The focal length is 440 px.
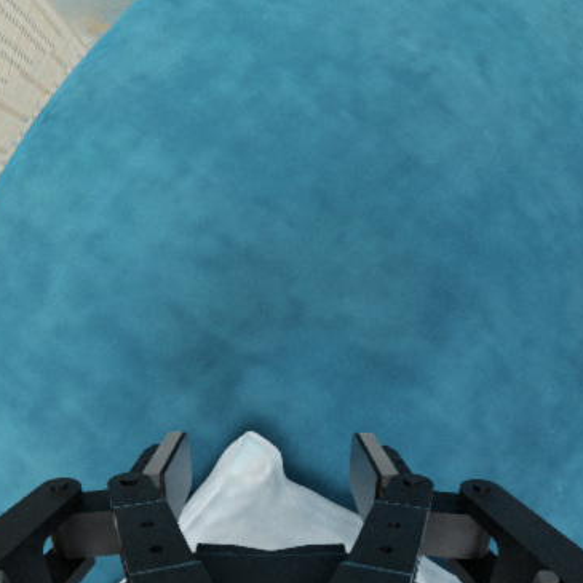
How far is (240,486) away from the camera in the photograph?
0.170 meters

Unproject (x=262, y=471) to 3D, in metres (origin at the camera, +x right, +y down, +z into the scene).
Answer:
(-0.012, 0.074, 0.170)

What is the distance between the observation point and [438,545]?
9.7cm

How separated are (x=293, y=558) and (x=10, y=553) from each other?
5.8cm

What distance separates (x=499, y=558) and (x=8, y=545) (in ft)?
0.352

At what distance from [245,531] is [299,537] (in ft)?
0.077

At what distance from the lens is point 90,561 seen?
0.093 metres

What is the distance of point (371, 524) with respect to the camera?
0.077m

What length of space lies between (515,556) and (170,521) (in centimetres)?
7.4

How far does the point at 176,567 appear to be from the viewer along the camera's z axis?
0.192ft

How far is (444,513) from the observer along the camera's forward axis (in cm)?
9.6

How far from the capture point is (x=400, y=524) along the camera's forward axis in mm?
76

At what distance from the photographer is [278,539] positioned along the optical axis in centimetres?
16.3

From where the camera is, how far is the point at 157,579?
0.055 meters

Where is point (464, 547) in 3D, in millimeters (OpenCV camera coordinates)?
(46, 65, 95)

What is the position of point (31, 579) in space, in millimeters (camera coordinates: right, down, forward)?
(-57, 59, 68)
